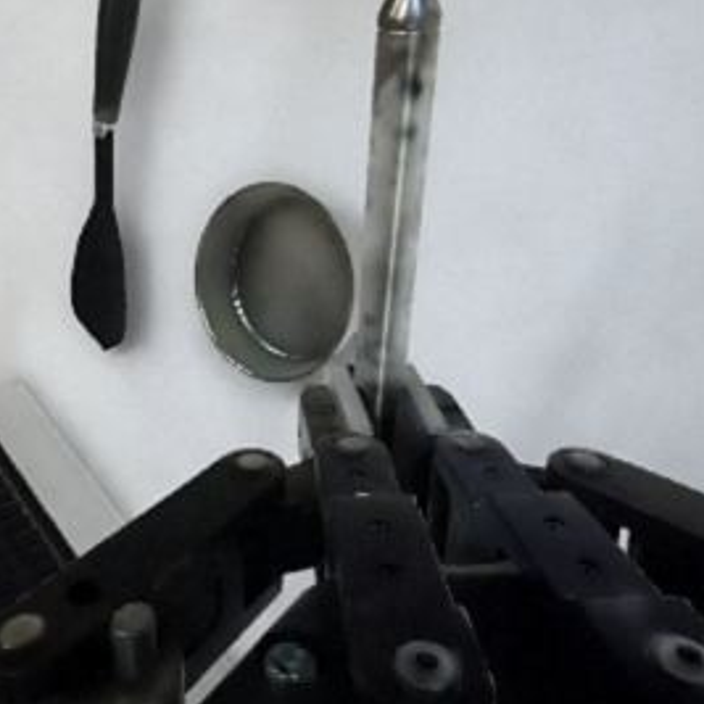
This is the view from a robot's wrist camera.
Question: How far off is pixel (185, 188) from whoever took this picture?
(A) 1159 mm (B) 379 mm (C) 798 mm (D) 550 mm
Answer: (B)

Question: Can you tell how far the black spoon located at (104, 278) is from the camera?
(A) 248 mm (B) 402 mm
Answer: (B)

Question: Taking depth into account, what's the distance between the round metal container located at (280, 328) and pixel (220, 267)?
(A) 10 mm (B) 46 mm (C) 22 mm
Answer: (B)

